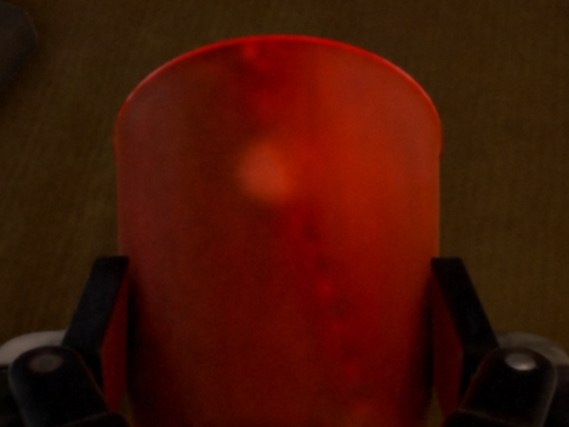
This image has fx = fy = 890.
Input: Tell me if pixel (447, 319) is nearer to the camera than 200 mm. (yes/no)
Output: Yes
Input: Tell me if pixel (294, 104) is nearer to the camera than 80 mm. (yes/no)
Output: No
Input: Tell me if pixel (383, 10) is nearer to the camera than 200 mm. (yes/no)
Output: No
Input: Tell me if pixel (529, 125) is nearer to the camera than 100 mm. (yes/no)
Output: No
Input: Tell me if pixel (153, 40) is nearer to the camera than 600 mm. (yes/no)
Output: Yes
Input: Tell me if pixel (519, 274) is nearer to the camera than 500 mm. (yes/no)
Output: Yes
